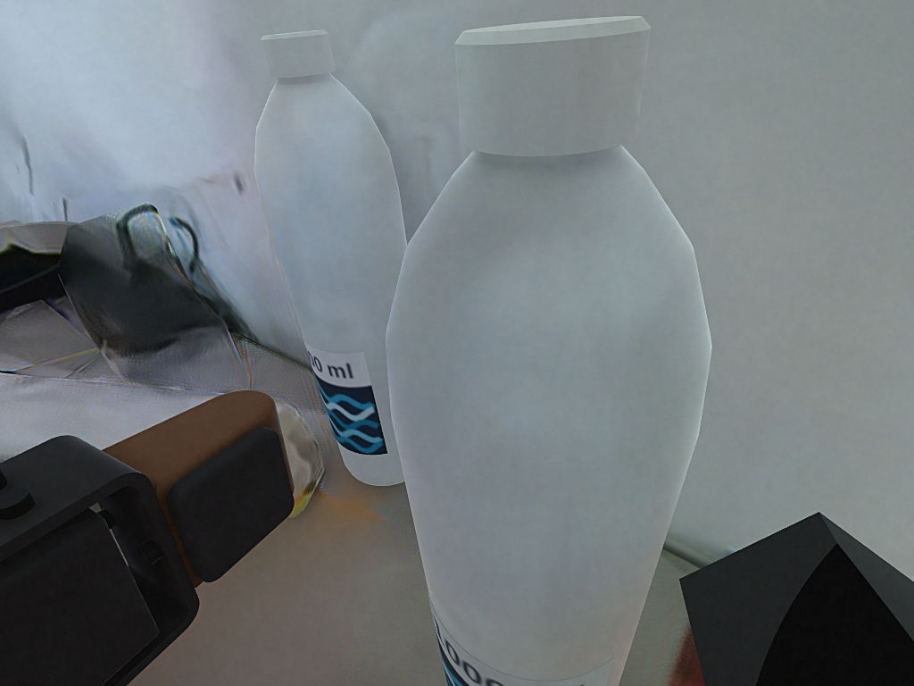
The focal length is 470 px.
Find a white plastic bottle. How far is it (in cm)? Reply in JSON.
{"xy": [522, 308], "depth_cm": 7.5}
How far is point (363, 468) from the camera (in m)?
0.342
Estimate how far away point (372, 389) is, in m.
0.296
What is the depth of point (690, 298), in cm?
8.3
